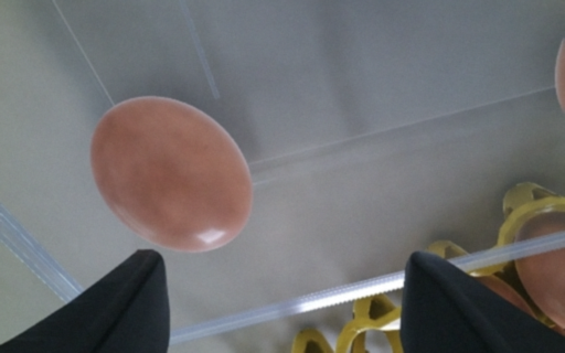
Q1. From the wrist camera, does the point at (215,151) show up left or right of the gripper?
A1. left

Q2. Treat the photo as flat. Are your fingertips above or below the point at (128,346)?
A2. In the photo, the fingertips are above the point at (128,346).

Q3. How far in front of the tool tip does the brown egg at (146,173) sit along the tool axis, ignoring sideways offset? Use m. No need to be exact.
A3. About 0.03 meters along the axis.

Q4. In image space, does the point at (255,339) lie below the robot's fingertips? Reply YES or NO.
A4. YES.

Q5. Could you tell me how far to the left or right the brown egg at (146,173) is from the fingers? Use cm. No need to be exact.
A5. 4 centimeters left, approximately.

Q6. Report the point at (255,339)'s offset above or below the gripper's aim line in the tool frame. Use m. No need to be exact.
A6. You'd move 0.13 meters down.

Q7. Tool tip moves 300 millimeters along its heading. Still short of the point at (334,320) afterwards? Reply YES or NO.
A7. NO

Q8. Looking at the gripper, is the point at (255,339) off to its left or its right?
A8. Left.

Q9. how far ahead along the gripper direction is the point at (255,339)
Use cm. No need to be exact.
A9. 14 centimeters more.

